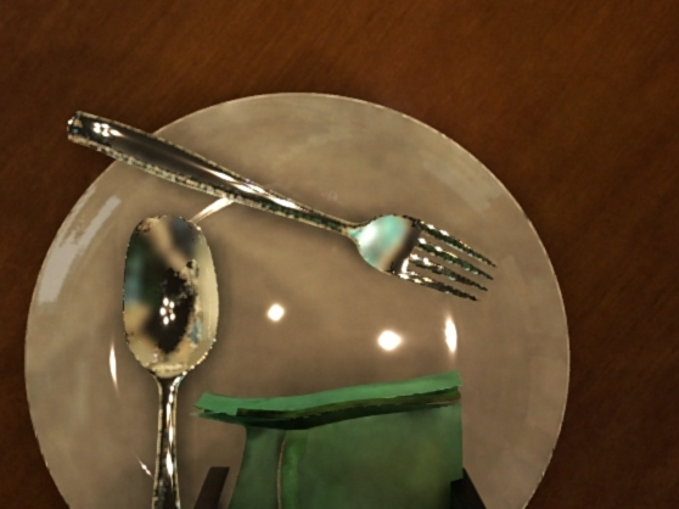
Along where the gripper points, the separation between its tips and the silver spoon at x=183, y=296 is 2.1 inches.
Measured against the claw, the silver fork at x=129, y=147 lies left.
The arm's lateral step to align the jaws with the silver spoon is 2.6 inches left.
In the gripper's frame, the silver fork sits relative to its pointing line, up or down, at 4.7 inches up.
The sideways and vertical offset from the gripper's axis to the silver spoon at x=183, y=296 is 2.6 inches left and 2.2 inches up.
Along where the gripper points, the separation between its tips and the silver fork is 1.2 inches.
